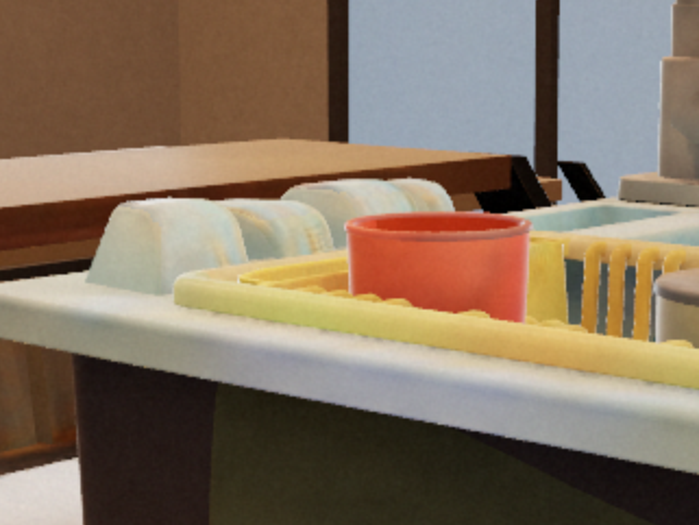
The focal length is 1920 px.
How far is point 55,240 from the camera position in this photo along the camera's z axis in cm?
70.6

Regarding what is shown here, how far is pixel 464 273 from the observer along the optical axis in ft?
1.392

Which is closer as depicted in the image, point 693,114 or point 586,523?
point 586,523

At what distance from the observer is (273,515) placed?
0.437m

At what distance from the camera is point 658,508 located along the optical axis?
36.5 centimetres

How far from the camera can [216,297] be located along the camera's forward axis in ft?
1.426

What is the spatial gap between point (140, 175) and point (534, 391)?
0.469 meters

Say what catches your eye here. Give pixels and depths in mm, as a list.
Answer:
- toy sink (327, 423): 422 mm
- yellow dish rack (264, 292): 426 mm

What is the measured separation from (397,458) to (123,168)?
444 mm

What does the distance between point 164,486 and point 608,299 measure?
0.422 feet

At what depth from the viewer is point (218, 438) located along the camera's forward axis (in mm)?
448

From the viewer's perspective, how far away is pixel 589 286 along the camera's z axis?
0.511 metres

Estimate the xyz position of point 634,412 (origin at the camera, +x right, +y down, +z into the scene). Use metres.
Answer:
(0.051, 0.027, 0.338)

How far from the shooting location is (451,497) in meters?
0.400

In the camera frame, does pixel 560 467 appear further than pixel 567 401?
Yes

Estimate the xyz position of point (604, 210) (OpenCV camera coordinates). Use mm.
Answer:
(87, -18, 650)

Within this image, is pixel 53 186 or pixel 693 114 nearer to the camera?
pixel 693 114
